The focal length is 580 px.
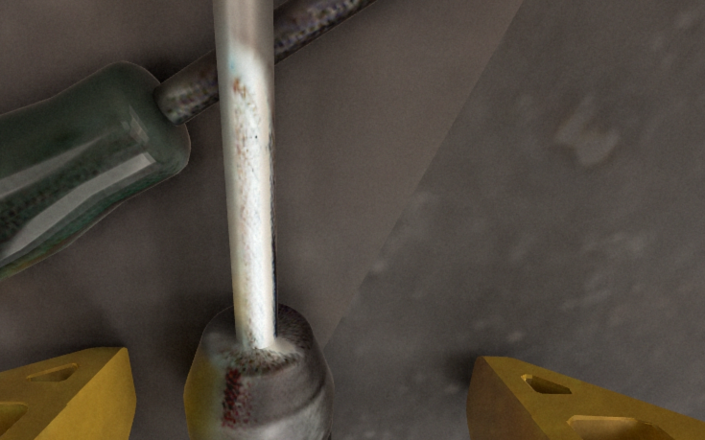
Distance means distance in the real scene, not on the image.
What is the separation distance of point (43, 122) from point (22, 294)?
1.50 inches

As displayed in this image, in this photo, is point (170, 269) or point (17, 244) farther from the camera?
point (170, 269)

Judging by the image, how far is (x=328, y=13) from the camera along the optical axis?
0.059 metres

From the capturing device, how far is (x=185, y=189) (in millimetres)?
78

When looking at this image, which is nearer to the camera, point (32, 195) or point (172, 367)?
point (32, 195)

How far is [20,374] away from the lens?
3.10 inches

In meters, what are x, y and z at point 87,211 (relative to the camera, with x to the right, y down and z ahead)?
(-0.030, -0.001, 0.063)

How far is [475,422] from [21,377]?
7.0 cm

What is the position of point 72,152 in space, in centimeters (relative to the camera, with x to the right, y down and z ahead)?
(-2.9, -0.7, 5.9)

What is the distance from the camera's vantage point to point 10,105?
2.76 inches

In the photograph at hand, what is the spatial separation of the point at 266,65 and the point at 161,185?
30 millimetres

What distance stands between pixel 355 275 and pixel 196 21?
0.139 ft

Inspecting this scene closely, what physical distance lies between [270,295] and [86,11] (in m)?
0.040

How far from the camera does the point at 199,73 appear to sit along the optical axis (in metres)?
0.061

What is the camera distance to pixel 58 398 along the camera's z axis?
2.86 inches

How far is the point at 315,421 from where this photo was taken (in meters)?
0.077

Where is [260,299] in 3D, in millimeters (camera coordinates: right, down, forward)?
(-11, 10, 70)

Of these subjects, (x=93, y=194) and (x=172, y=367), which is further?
(x=172, y=367)

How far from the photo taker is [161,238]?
0.082 m

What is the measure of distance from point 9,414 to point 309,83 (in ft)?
0.187

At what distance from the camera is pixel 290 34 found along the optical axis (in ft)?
0.195
